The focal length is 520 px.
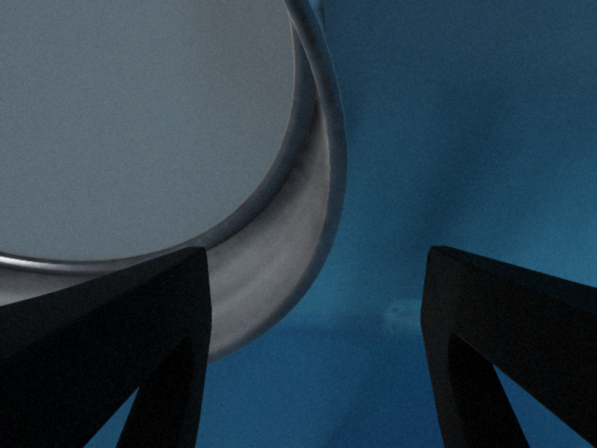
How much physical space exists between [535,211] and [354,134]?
0.193ft

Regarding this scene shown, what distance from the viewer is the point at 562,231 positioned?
0.151 metres

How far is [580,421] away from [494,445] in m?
0.026

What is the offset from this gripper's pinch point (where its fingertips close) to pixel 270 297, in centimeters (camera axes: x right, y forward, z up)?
(-0.9, 3.5, -0.7)

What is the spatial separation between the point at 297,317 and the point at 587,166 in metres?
0.100

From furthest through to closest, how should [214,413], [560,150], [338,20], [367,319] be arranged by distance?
[367,319], [214,413], [560,150], [338,20]

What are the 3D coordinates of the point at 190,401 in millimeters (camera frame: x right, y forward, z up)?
(-14, 68, -23)

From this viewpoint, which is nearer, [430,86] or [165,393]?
[165,393]

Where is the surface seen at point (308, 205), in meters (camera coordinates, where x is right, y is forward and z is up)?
(0.002, 0.112, 0.004)

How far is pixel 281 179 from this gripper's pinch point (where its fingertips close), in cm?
5.4

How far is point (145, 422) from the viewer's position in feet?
0.210

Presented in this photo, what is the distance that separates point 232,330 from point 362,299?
0.205ft

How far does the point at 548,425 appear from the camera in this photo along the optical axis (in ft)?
0.543

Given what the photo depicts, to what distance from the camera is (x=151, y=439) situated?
6.3 centimetres

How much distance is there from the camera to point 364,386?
0.169m

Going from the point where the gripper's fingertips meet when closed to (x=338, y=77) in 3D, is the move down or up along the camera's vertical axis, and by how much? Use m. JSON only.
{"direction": "up", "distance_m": 0.042}

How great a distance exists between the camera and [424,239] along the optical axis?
15.3 cm

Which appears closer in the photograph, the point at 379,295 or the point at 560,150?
the point at 560,150

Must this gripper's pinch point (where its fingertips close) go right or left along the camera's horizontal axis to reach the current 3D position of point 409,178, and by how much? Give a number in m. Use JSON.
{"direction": "right", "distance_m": 0.026}

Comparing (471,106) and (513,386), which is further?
(513,386)

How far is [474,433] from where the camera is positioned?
0.207 ft

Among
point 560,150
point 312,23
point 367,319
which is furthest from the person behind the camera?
point 367,319

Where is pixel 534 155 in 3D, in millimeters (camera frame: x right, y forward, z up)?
(59, 130, 17)

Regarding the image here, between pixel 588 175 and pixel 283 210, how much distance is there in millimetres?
80

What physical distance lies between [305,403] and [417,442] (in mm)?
36

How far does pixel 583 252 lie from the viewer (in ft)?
0.518

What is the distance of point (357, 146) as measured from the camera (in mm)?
128
